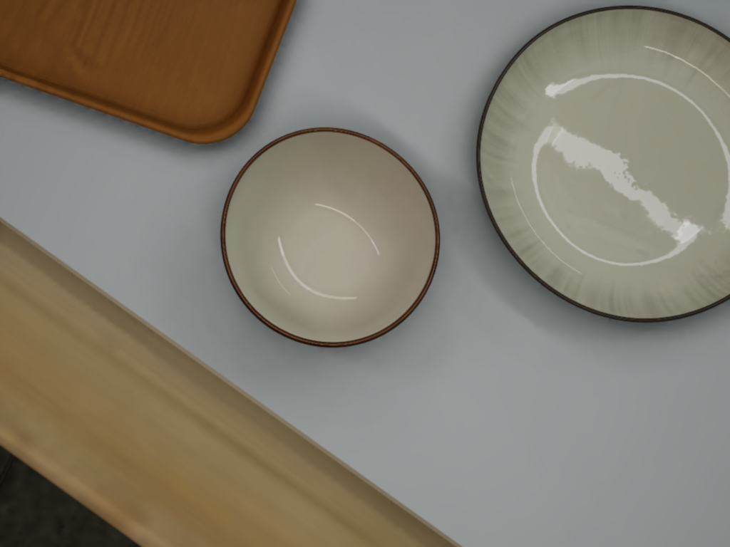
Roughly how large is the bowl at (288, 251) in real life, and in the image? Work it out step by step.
Actual size ~ 11.6 cm
Edge pixels: (230, 188), (429, 287)
Apparent size = sqrt((429 - 230)**2 + (287 - 188)**2) = 222 px
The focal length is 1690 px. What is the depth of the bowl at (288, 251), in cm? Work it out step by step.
Distance = focal length * actual size / apparent size = 1690 * 11.6 / 222 = 88.3 cm
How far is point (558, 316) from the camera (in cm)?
94.2
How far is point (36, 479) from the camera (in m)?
1.557
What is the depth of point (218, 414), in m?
0.941
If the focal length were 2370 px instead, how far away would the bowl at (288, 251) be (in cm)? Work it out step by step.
Distance = focal length * actual size / apparent size = 2370 * 11.6 / 222 = 123.8 cm
